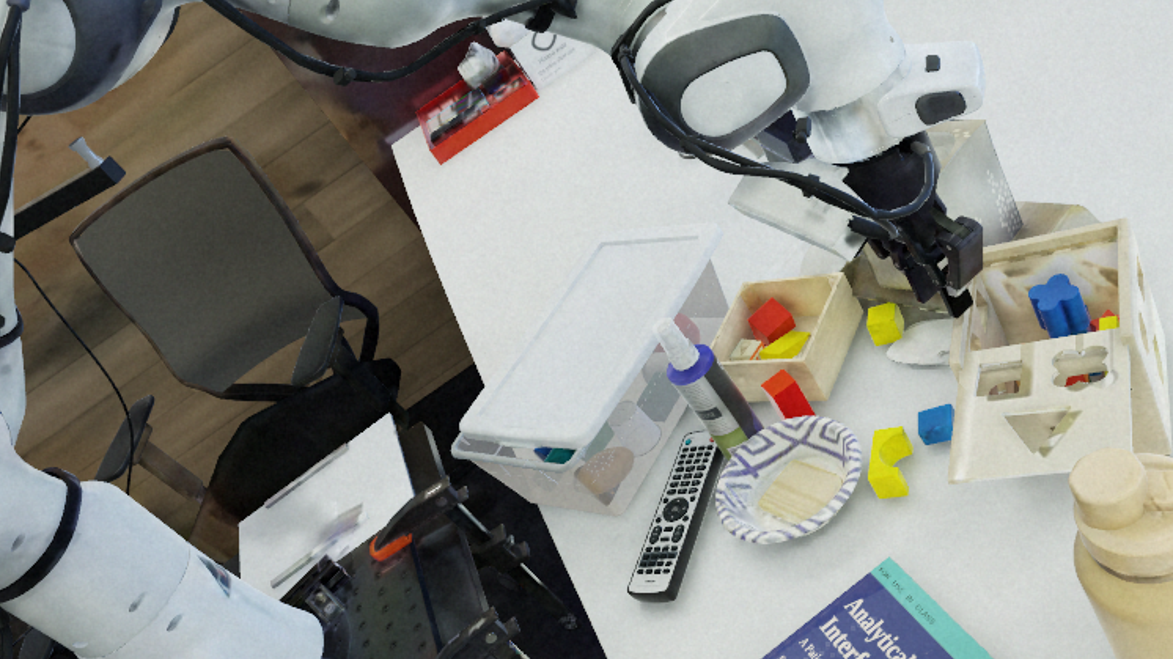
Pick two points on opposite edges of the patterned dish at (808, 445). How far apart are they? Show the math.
Physical size: about 15.1 cm
Edges: (732, 536), (844, 424)
Size in pixels = sqrt((844 - 732)^2 + (536 - 424)^2) = 158 px
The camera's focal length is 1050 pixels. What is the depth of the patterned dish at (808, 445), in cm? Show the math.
Depth = focal length * physical size / size in pixels = 1050 * 15.1 / 158 = 100.3 cm
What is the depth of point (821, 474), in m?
1.01
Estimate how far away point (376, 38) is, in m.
0.63
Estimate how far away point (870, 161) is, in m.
0.74
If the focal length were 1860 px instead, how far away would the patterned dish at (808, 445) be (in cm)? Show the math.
Depth = focal length * physical size / size in pixels = 1860 * 15.1 / 158 = 177.8 cm
